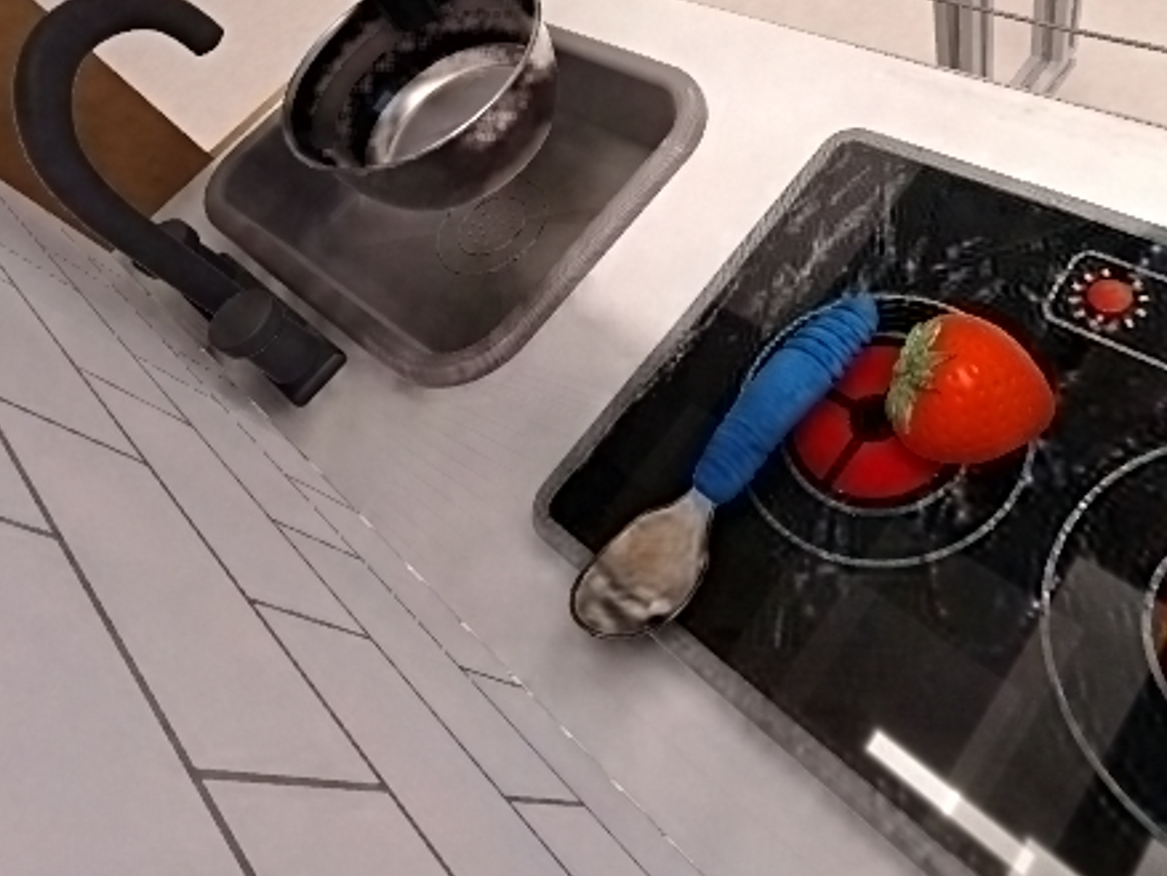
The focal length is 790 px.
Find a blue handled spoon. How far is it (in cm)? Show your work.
Position in the image: (662, 587)
Edges: (591, 635), (878, 314)
Size in the image = √((878 − 591)² + (635 − 314)²) = 431 px
Actual size ≈ 12.9 cm
Depth = focal length × actual size / size in the image = 790 × 12.9 / 431 = 23.6 cm
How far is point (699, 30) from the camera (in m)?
0.375
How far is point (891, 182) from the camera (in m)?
0.290
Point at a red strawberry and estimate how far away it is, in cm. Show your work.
Position in the image: (960, 408)
Edges: (893, 428), (1025, 353)
Size in the image = √((1025 − 893)² + (428 − 353)²) = 152 px
Actual size ≈ 3.9 cm
Depth = focal length × actual size / size in the image = 790 × 3.9 / 152 = 20.3 cm
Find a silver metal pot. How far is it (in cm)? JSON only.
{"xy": [430, 115], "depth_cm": 37.4}
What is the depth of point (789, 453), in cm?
24.6
